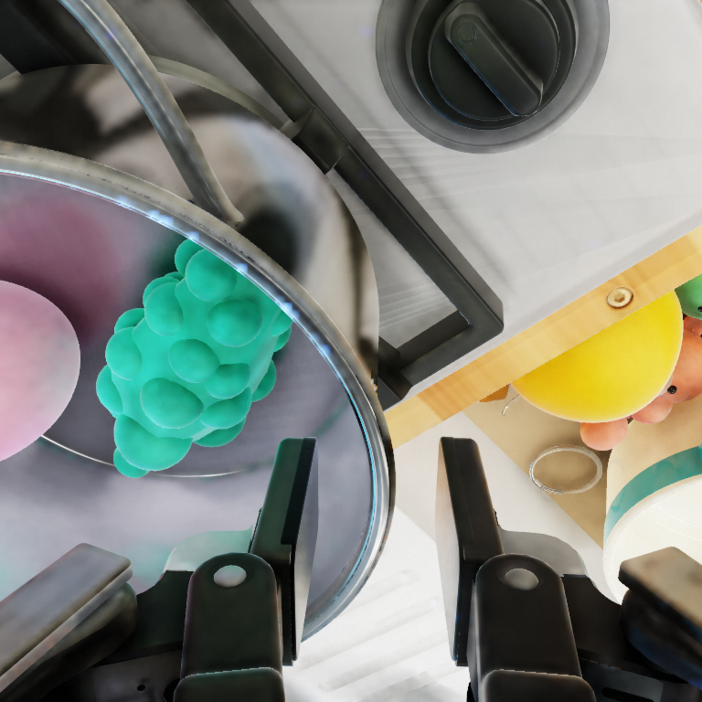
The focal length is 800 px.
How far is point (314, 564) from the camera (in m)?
0.175
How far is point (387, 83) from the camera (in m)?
0.180
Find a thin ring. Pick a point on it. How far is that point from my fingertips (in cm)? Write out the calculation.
Where the fingertips would meet: pixel (375, 473), depth ≈ 15.5 cm
Thin ring: pixel (561, 448), depth ≈ 38.2 cm
Ahead = object depth - fingertip depth = 38.2 - 15.5 = 22.7 cm
Right of the fingertips ≈ 9.7 cm
Down from the fingertips ≈ 2.3 cm
Distance = sqrt(ahead^2 + right^2 + down^2) = sqrt(22.7^2 + 9.7^2 + 2.3^2) = 24.8 cm
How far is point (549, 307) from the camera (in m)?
0.212
